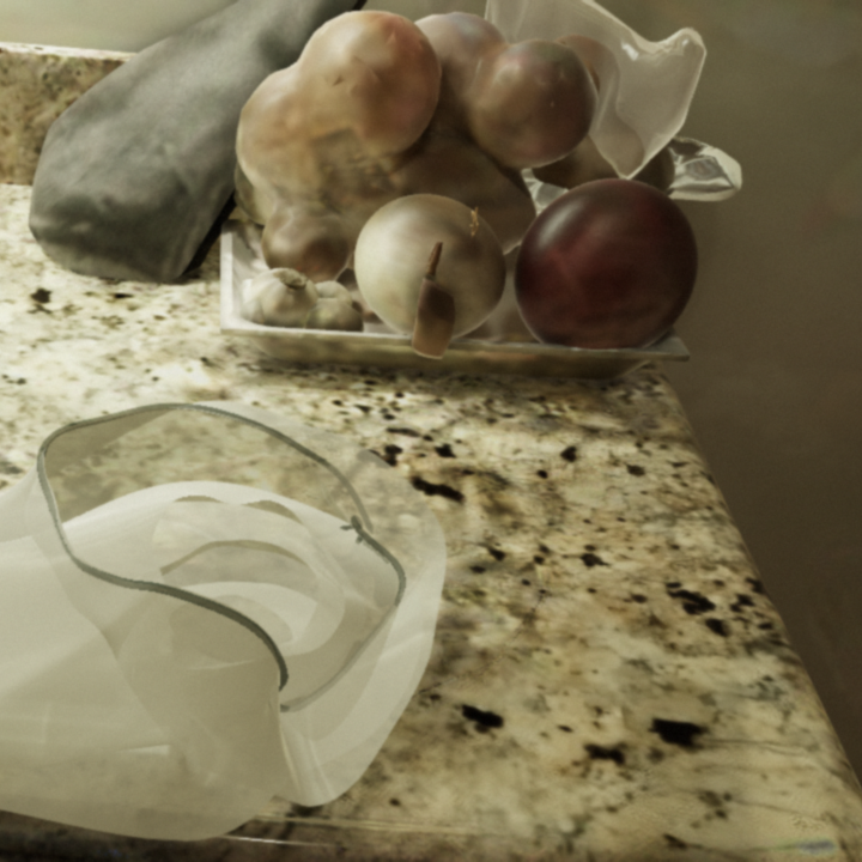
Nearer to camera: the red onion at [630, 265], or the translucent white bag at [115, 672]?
The translucent white bag
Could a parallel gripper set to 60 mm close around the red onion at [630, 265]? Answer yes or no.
No
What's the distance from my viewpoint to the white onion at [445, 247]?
769 mm
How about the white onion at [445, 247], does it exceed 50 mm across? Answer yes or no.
Yes
